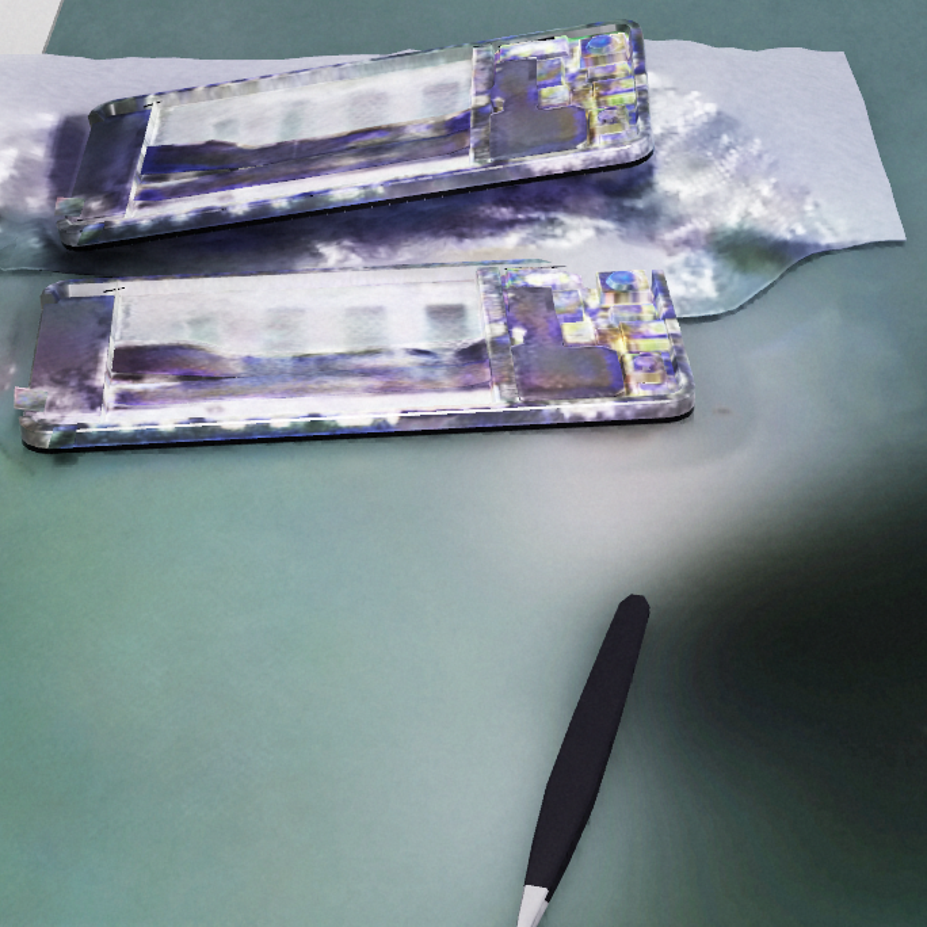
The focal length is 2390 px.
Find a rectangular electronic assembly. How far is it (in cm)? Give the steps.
Location: (395, 317)
Edges: (31, 368), (681, 336)
Apparent span = sqrt((681 - 31)^2 + (368 - 336)^2) = 651 px
Actual span: about 16.4 cm
Distance from the camera = focal length * actual span / apparent span = 2390 * 16.4 / 651 = 60.2 cm
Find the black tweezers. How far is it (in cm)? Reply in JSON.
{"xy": [569, 778], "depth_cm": 46.7}
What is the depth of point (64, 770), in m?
0.479
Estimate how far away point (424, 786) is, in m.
0.474
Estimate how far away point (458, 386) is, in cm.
59.1
